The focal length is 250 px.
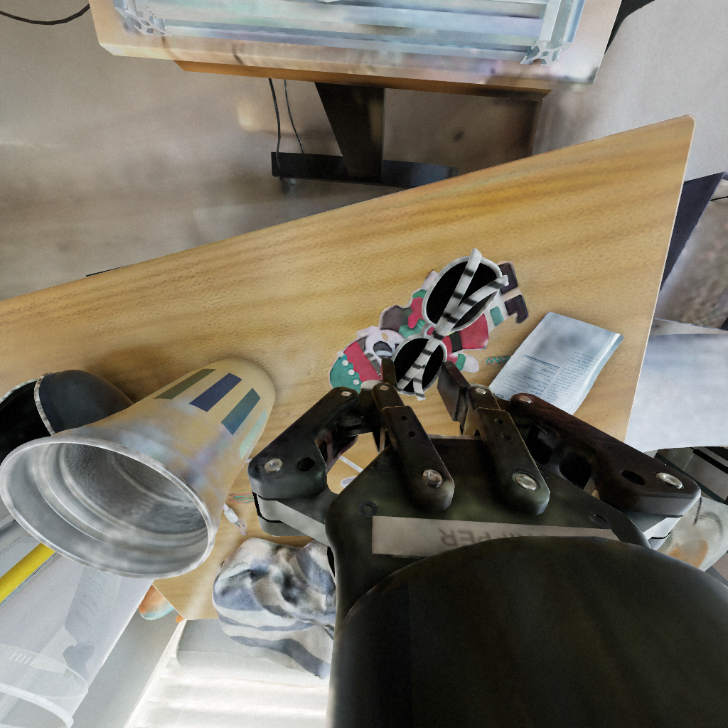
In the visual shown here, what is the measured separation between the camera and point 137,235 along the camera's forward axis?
105.4cm

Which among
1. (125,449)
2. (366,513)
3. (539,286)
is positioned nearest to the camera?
(366,513)

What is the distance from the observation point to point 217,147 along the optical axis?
920 mm

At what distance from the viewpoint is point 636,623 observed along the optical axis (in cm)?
2.7

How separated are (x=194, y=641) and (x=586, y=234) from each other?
1.490m

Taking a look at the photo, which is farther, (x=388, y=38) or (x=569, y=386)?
(x=388, y=38)

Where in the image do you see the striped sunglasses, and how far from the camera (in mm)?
[446, 296], 134 mm

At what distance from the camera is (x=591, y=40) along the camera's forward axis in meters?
0.289

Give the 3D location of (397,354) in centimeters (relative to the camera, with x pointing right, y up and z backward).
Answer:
(2.1, 0.6, -15.9)

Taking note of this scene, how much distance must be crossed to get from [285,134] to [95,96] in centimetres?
66.7

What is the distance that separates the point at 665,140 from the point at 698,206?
715 mm

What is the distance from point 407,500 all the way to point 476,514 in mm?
18

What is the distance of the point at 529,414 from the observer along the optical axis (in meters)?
0.110

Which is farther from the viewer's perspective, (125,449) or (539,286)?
(539,286)

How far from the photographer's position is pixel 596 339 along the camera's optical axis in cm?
18.2

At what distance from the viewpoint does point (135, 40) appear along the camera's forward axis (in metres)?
0.309

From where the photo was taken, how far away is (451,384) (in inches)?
5.60

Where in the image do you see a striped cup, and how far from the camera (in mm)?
(180, 463), 113 mm

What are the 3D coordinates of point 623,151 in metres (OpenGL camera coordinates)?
(0.155, 0.127, -0.151)
